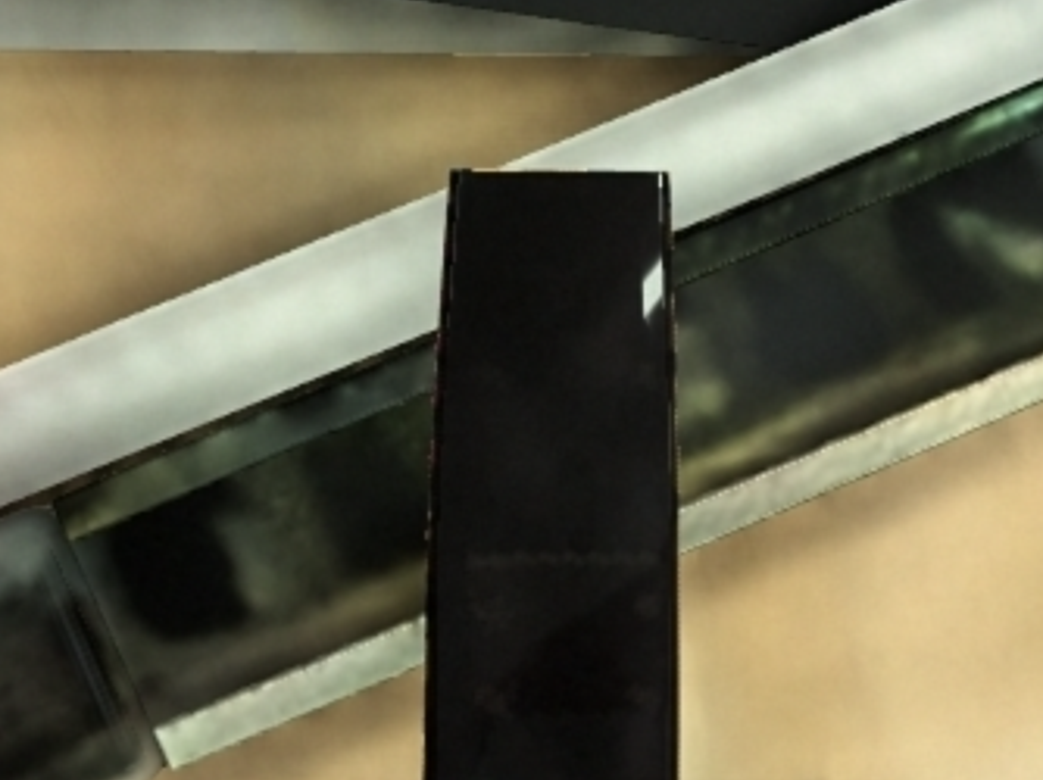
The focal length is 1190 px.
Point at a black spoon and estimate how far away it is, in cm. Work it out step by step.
Location: (541, 628)
Endpoints: (425, 673), (680, 679)
Apparent size = √((680 − 425)² + (679 − 673)²) = 255 px
Real size ≈ 2.1 cm
Distance = focal length × real size ÷ apparent size = 1190 × 2.1 ÷ 255 = 9.8 cm
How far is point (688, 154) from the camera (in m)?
0.154
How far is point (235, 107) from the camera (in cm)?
17.1
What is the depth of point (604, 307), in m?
0.088
